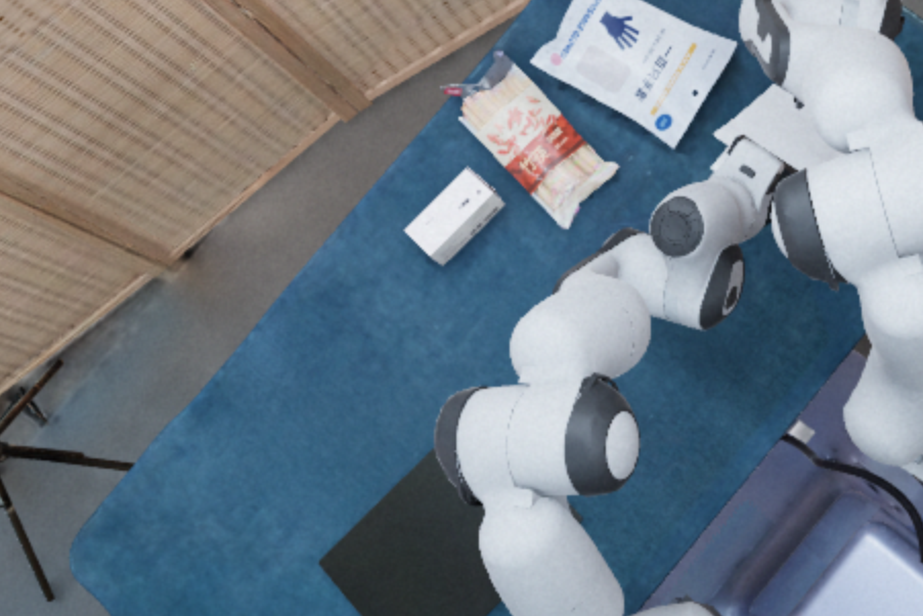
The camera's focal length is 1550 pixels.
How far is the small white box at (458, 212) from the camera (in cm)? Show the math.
True size ≈ 13.1 cm
Opposite edges: (421, 249), (487, 184)
Apparent size = √((487 − 421)² + (249 − 184)²) = 93 px
Distance from the camera = focal length × true size / apparent size = 1550 × 13.1 / 93 = 218.3 cm
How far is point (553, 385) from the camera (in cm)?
155.7
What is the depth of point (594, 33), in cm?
223.2
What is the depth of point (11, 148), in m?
2.541
